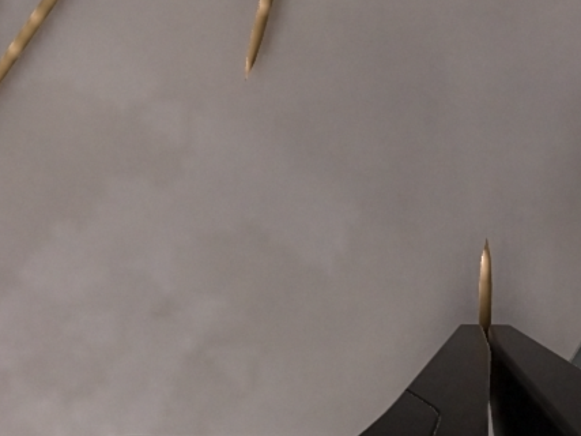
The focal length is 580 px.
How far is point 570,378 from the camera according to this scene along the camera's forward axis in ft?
0.240

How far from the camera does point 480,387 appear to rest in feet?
0.237

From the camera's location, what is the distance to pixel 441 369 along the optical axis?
79mm

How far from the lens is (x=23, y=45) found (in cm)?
12.1
